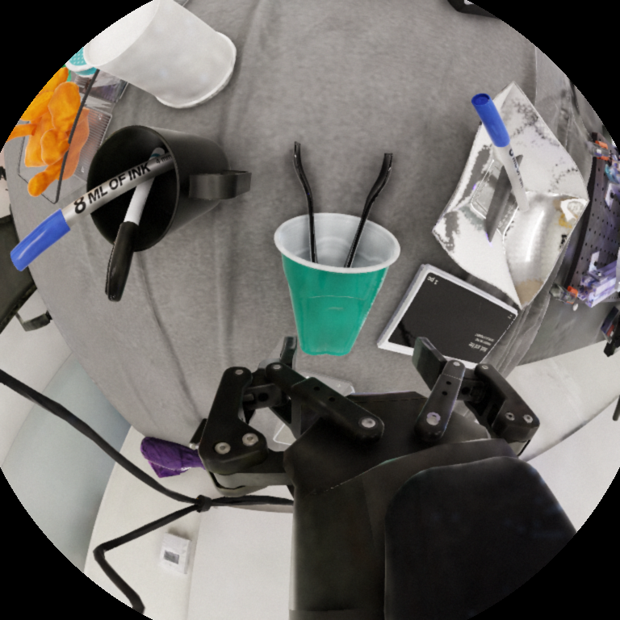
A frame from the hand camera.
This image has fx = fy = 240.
front-most of the marker pen at (118, 184), the black plastic utensil at (383, 175): the marker pen
the marker pen at (118, 184)–the black plastic utensil at (383, 175) distance: 20.6 centimetres
more remote of the white cup at (207, 67) and the surface at (171, 211): the surface at (171, 211)
closer: the surface at (550, 349) or the green cup at (333, 303): the green cup at (333, 303)
the surface at (257, 262) observed depth: 24.3 centimetres
